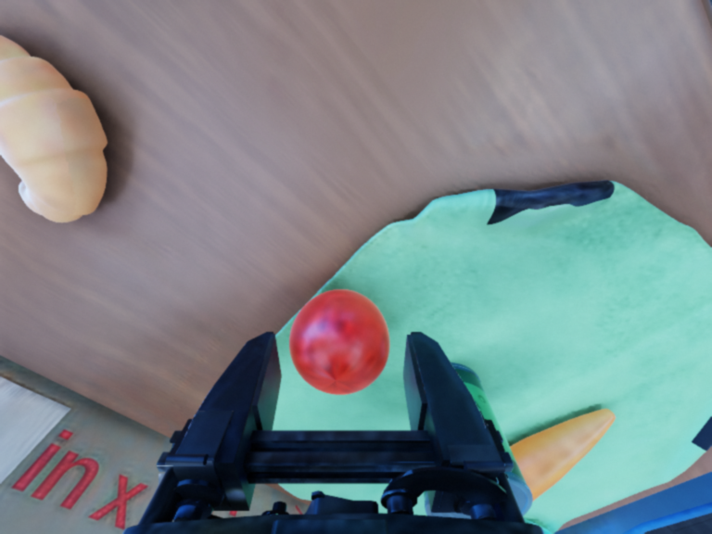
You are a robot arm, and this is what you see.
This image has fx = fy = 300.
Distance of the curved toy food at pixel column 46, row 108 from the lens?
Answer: About 9.6 cm from the camera.
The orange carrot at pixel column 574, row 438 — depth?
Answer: Roughly 18.1 cm from the viewpoint.
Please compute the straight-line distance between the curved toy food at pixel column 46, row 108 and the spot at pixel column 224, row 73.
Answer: Approximately 5.6 cm.
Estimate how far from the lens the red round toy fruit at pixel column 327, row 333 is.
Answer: Around 11.4 cm.
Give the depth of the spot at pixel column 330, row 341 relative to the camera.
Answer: 11.3 cm, roughly.
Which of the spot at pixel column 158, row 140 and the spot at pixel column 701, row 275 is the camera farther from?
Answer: It's the spot at pixel column 701, row 275.
